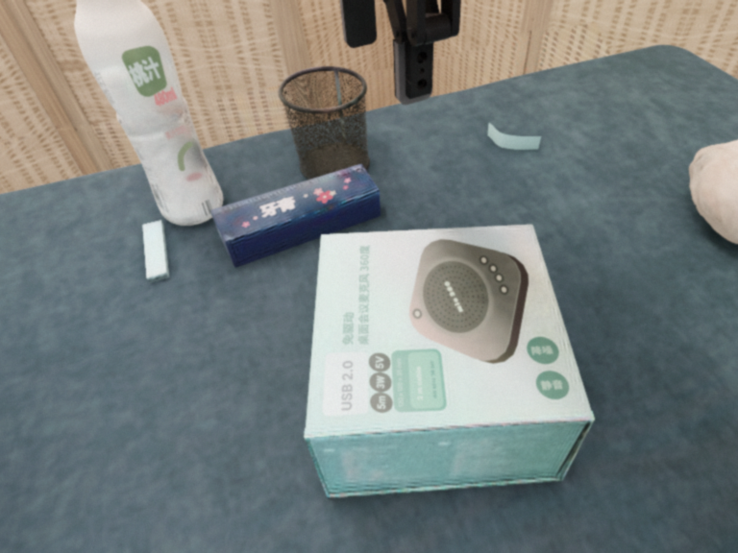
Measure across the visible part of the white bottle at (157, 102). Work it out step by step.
Real size ≈ 6.0 cm
Opposite edges: (119, 121), (181, 91)
Apparent size = √((181 − 119)² + (121 − 91)²) = 69 px
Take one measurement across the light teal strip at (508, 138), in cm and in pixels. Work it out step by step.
Real size ≈ 6.5 cm
Opposite edges: (488, 133), (538, 146)
Apparent size = √((538 − 488)² + (146 − 133)²) = 52 px
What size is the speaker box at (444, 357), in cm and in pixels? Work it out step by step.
Real size ≈ 16.0 cm
Opposite edges: (310, 367), (571, 348)
Apparent size = √((571 − 310)² + (367 − 348)²) = 262 px
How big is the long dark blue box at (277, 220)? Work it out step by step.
Real size ≈ 15.8 cm
Opposite edges: (222, 239), (377, 187)
Apparent size = √((377 − 222)² + (239 − 187)²) = 163 px
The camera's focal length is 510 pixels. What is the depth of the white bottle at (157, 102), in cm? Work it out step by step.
Distance = focal length × real size ÷ apparent size = 510 × 6.0 ÷ 69 = 44.3 cm
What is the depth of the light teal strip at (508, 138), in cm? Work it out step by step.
Distance = focal length × real size ÷ apparent size = 510 × 6.5 ÷ 52 = 63.8 cm
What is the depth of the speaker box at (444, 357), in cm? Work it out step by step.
Distance = focal length × real size ÷ apparent size = 510 × 16.0 ÷ 262 = 31.1 cm
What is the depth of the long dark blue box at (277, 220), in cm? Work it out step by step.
Distance = focal length × real size ÷ apparent size = 510 × 15.8 ÷ 163 = 49.4 cm
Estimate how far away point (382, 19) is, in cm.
135.0
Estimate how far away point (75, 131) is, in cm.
114.3
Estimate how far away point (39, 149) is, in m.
1.10
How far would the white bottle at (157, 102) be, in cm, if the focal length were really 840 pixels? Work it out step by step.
Distance = focal length × real size ÷ apparent size = 840 × 6.0 ÷ 69 = 73.0 cm
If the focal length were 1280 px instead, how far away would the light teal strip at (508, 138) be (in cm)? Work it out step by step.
Distance = focal length × real size ÷ apparent size = 1280 × 6.5 ÷ 52 = 160.0 cm
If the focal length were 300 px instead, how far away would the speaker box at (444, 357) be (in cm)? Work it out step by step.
Distance = focal length × real size ÷ apparent size = 300 × 16.0 ÷ 262 = 18.3 cm
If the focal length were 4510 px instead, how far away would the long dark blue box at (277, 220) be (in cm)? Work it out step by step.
Distance = focal length × real size ÷ apparent size = 4510 × 15.8 ÷ 163 = 437.2 cm
